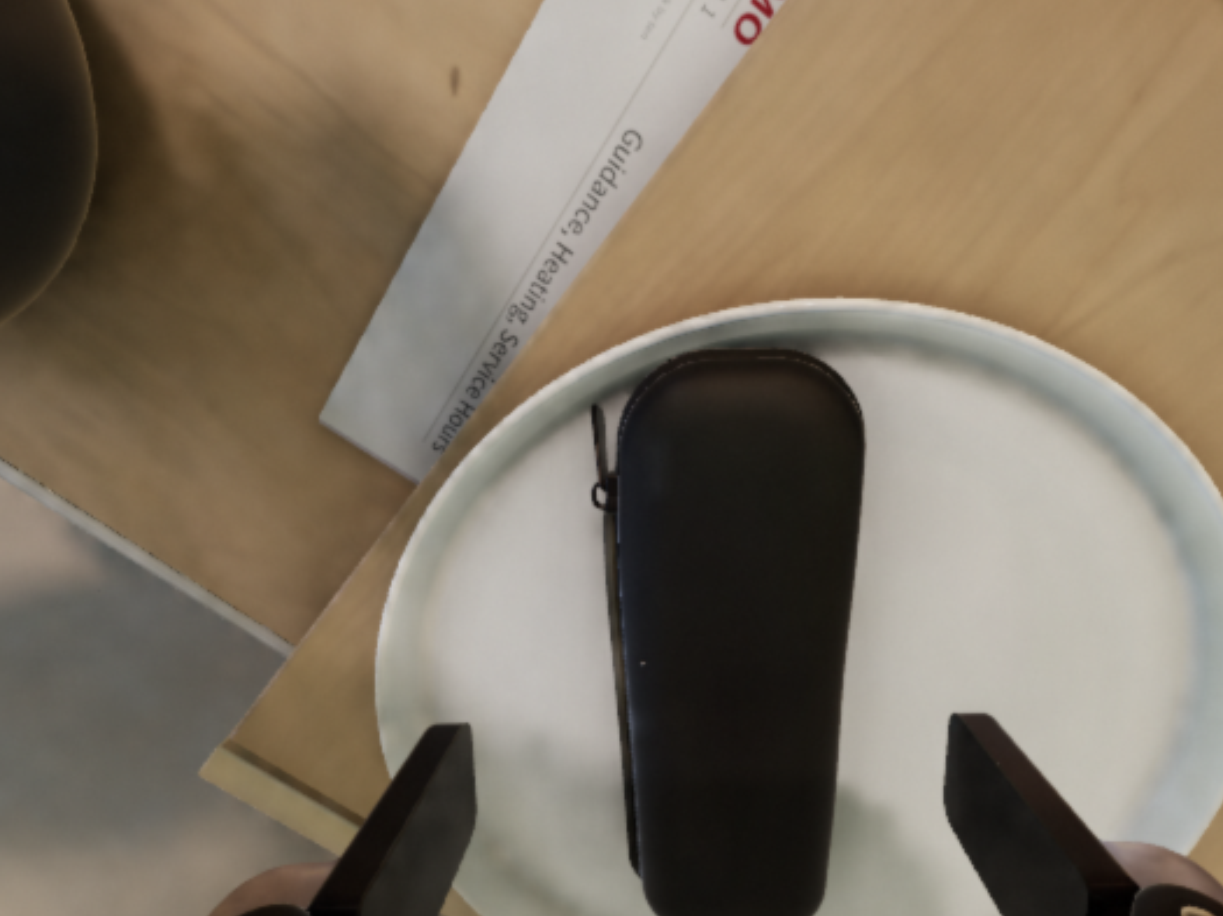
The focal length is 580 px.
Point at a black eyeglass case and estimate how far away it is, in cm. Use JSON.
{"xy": [720, 469], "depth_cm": 12.9}
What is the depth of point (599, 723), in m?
0.195
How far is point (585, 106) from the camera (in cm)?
17.5
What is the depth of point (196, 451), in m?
0.214
